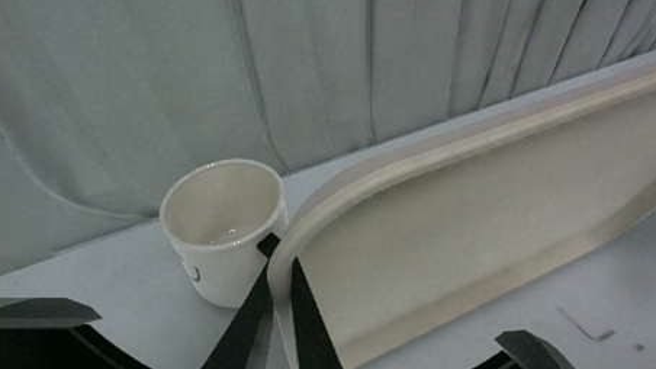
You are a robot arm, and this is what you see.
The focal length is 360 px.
[request] Tell me how far into the scene the beige plate at (524, 212) sits, measured from the camera. In cm, please.
[reply] 19.9
[request] How far is it from the point at (228, 320) over to the beige plate at (524, 212) in cm?
[reply] 22.6
[request] What's the distance from my viewpoint to the point at (45, 262) in cm?
[reply] 33.8
[request] The point at (608, 247) — depth in cm?
[reply] 32.6
[request] I want to know how far the point at (132, 124) is from the camera. In cm, please.
[reply] 29.9
